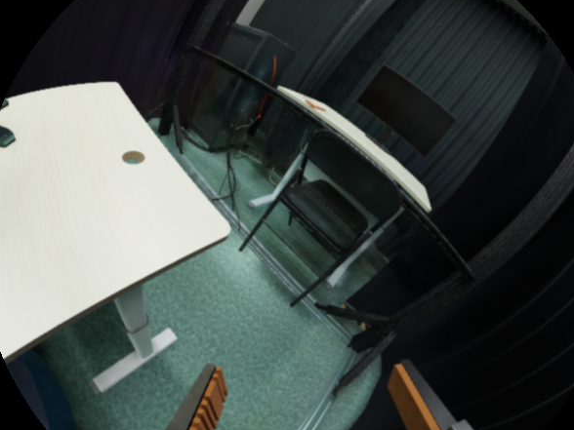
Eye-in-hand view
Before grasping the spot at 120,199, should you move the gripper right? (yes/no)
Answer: no
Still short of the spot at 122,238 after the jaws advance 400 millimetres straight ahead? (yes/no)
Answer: no
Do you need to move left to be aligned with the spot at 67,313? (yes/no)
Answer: yes
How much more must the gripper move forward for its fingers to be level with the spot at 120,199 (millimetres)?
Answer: approximately 210 millimetres
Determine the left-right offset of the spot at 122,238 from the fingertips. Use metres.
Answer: left by 0.24 metres
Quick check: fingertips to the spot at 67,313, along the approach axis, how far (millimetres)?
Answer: approximately 58 millimetres
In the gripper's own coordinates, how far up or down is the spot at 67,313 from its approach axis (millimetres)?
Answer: down by 40 millimetres
